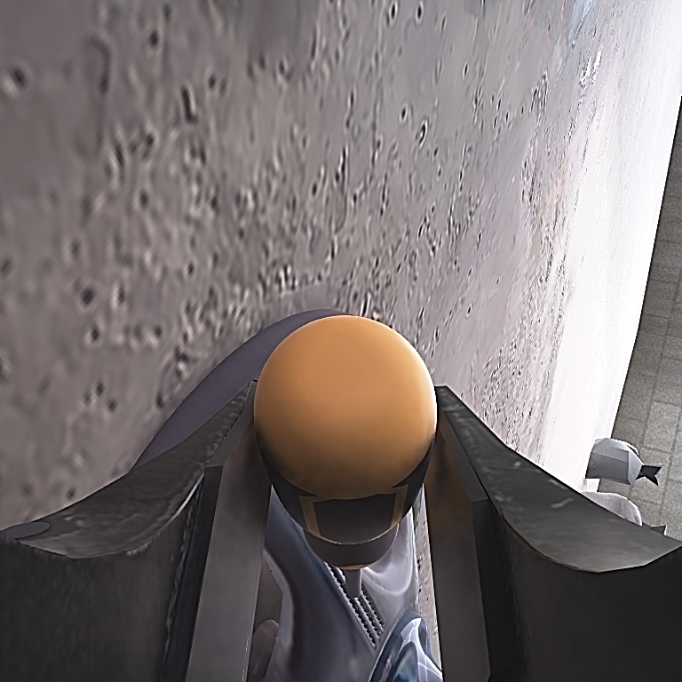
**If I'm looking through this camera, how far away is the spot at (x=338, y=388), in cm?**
10.5 cm

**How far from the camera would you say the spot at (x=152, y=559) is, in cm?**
7.3 cm

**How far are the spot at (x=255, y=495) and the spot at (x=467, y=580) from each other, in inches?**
1.8 in

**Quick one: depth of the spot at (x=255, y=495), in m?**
0.126 m

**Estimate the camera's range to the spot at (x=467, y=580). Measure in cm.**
9.3 cm

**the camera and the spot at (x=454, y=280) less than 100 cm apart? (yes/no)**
yes

